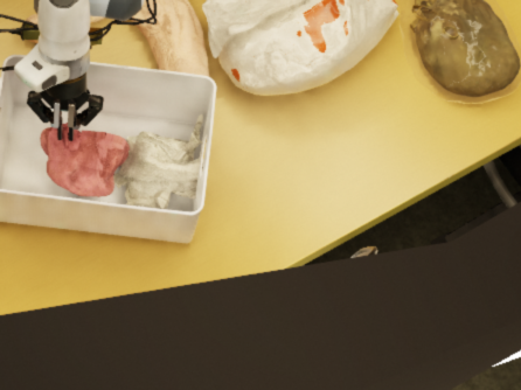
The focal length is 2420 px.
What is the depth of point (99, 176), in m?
4.297
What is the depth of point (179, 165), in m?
4.341
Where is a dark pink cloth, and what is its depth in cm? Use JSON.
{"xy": [84, 167], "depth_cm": 429.4}
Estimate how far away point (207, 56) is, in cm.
454.6
